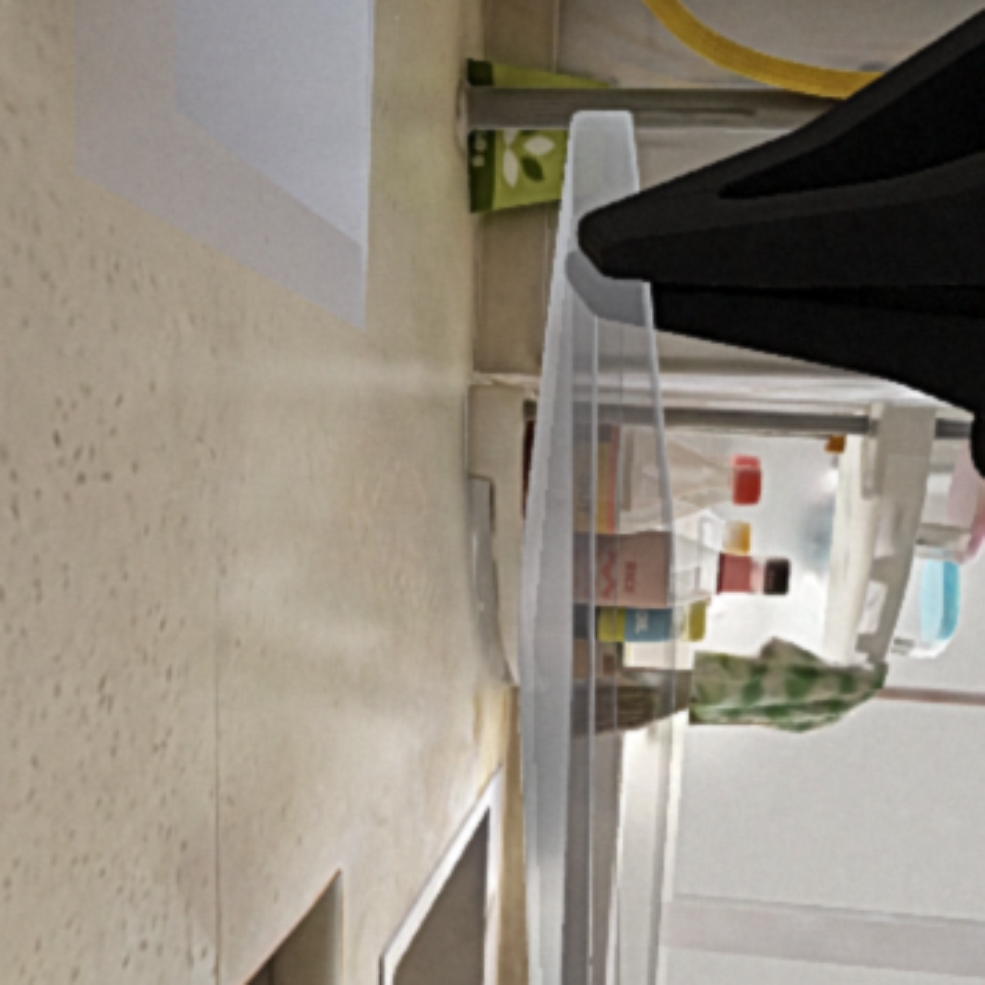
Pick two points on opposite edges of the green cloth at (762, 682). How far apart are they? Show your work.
True size ≈ 15.5 cm
Opposite edges: (692, 677), (876, 692)
Size in the image = √((876 - 692)² + (692 - 677)²) = 185 px
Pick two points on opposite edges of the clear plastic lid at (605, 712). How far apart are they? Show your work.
True size ≈ 1.0 cm
Opposite edges: (520, 712), (672, 712)
Size in the image = 672 - 520 = 152 px
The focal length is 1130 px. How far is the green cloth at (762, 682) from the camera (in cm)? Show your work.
Distance from the camera = focal length · true size / size in the image = 1130 · 15.5 / 185 = 94.7 cm
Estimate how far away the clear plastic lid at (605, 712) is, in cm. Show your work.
Distance from the camera = focal length · true size / size in the image = 1130 · 1.0 / 152 = 7.4 cm
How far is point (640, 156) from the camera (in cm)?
82.2
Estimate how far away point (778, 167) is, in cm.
12.8
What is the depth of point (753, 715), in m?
0.964
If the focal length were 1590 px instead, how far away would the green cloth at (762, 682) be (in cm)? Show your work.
Distance from the camera = focal length · true size / size in the image = 1590 · 15.5 / 185 = 133.2 cm
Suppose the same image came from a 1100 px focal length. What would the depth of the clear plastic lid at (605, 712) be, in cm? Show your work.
Distance from the camera = focal length · true size / size in the image = 1100 · 1.0 / 152 = 7.2 cm
